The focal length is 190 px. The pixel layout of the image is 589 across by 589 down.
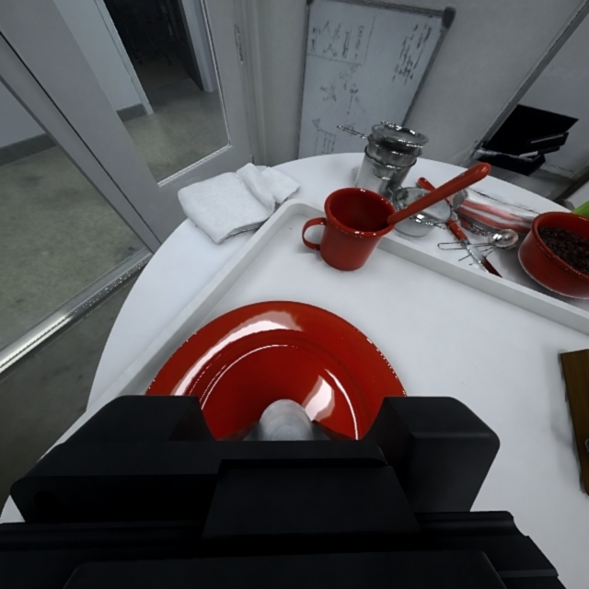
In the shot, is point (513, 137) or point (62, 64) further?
point (513, 137)

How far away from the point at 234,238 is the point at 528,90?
124.0 cm

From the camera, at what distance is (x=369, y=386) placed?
0.198m

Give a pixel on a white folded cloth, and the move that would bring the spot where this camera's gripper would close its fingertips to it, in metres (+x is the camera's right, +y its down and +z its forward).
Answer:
(221, 212), offset (-0.112, -0.230, 0.174)

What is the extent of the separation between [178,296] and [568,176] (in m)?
1.493

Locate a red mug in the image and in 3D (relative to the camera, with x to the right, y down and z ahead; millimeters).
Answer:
(371,208), at (108, -121, 268)

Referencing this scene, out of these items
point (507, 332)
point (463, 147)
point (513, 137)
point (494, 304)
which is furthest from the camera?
point (463, 147)

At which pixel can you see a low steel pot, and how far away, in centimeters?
(410, 225), 32.2 centimeters

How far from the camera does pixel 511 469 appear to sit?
0.603ft

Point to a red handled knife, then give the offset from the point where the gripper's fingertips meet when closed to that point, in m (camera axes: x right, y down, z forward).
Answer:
(480, 259), offset (0.320, -0.154, 0.182)

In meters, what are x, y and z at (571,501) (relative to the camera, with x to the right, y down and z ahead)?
(0.255, 0.190, 0.175)

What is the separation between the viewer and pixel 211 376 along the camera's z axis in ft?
0.664

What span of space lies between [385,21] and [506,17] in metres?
0.404

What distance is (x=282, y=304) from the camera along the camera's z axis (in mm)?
227

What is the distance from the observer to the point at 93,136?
0.721 meters

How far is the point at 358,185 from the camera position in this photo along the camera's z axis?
0.391 meters

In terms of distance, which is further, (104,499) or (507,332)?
(507,332)

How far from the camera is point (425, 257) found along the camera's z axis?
0.289 m

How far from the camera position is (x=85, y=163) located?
727 millimetres

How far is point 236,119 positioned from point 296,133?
1.265 feet

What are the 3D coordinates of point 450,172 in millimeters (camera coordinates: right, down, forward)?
(380, -297, 463)
